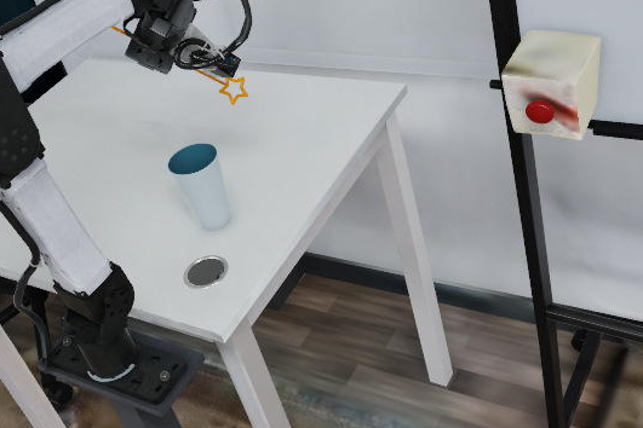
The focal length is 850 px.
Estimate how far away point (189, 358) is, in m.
1.089
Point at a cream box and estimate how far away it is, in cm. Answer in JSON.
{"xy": [562, 84], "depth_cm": 103.4}
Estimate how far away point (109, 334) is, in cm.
103.8
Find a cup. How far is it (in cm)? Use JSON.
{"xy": [202, 174], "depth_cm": 124.3}
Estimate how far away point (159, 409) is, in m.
1.033
